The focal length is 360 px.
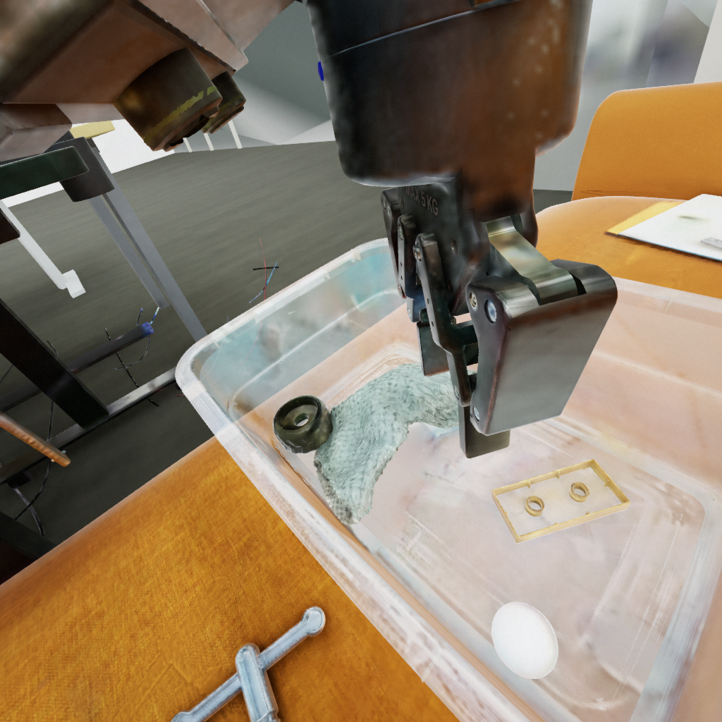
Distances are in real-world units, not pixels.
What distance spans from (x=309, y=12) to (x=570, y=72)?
0.229ft

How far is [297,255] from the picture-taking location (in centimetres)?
204.4

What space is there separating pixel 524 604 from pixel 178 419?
1.176m

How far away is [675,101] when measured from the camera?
2.119ft

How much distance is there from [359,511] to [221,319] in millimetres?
1552

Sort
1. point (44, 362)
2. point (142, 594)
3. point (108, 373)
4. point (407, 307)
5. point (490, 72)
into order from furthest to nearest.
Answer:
1. point (108, 373)
2. point (44, 362)
3. point (142, 594)
4. point (407, 307)
5. point (490, 72)

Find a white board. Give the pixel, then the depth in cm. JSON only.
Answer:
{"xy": [699, 213], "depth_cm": 57.1}

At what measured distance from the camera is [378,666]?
0.769 feet

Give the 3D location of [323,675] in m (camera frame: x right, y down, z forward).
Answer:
(-0.025, 0.210, 0.238)

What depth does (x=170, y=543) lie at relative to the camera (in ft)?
1.078

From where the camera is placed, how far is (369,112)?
9.3 centimetres

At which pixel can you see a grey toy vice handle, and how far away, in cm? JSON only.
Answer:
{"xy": [259, 703], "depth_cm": 22.9}

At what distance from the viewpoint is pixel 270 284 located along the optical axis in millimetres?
1817

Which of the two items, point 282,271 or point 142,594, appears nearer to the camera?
point 142,594

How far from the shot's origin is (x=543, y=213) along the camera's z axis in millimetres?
761

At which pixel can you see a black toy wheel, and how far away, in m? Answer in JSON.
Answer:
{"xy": [291, 415], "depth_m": 0.374}

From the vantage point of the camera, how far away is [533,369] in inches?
3.82

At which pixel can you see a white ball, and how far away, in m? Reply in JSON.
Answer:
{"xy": [533, 657], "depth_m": 0.194}

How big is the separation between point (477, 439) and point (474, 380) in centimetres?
3.8

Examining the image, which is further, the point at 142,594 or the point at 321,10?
the point at 142,594

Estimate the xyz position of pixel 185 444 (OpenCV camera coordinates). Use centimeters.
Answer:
(-52.6, 25.0, 106.4)
